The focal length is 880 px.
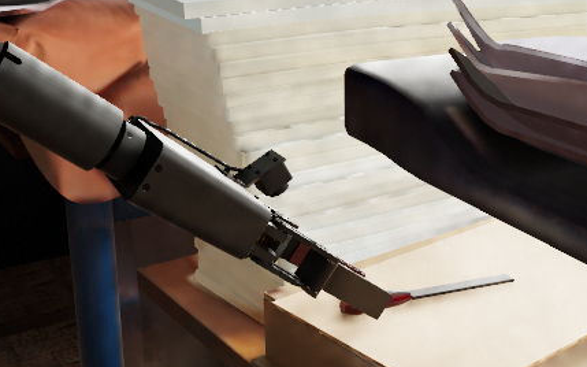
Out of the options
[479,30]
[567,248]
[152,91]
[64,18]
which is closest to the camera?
[567,248]

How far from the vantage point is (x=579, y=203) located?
1.043 ft

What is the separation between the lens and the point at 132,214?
4.561 ft

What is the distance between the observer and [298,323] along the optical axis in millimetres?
720

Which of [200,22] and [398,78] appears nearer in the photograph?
[398,78]

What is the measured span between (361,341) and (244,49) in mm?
265

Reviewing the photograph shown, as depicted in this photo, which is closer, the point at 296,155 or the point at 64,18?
the point at 296,155

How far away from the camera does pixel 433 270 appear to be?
2.568ft

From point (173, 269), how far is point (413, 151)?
2.154 ft

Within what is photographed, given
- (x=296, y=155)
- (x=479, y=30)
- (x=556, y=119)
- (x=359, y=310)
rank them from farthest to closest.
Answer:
(x=296, y=155), (x=359, y=310), (x=479, y=30), (x=556, y=119)

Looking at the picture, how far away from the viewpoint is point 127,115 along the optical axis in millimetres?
1128

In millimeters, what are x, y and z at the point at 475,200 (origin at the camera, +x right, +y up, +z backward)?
(73, -7, -354)

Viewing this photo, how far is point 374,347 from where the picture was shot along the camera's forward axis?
655mm

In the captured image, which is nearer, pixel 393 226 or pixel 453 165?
pixel 453 165

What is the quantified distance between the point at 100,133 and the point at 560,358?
39.2 centimetres

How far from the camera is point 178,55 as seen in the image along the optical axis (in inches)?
32.27

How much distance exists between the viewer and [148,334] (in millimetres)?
1932

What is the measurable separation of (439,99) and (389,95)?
2.6cm

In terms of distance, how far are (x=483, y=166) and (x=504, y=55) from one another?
4.6 cm

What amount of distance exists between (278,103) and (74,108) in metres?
0.268

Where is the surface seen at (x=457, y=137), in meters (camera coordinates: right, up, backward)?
(0.070, 0.020, -0.375)

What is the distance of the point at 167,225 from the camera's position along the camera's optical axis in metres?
1.861

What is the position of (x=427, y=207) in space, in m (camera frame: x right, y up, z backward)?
(0.133, -0.024, -0.875)
